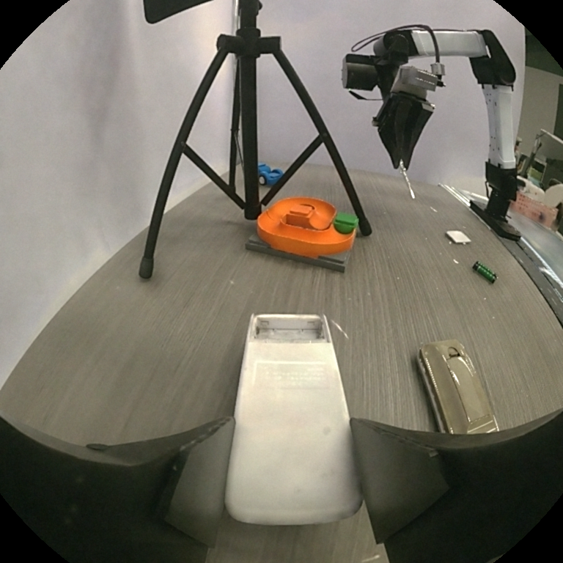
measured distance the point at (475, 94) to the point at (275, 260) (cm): 91.6
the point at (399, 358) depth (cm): 18.3
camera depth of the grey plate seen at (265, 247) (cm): 29.4
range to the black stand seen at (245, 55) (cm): 19.1
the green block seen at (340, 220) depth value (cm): 30.4
